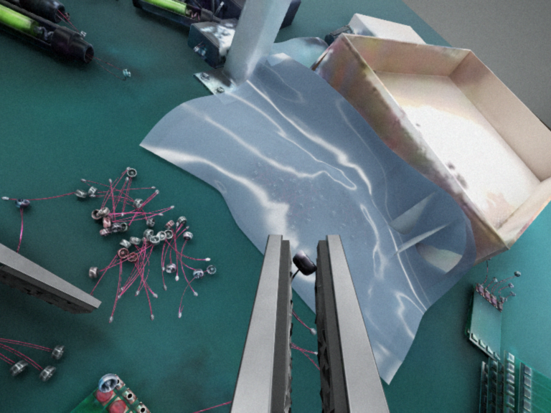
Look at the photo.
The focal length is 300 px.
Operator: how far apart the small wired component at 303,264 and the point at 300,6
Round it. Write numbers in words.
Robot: Sixty-nine centimetres.
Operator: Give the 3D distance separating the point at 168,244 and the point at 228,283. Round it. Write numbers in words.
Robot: Six centimetres.
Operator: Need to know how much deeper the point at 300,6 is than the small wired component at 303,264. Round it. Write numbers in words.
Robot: Fifty-four centimetres.
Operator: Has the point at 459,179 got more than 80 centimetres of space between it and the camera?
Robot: No.
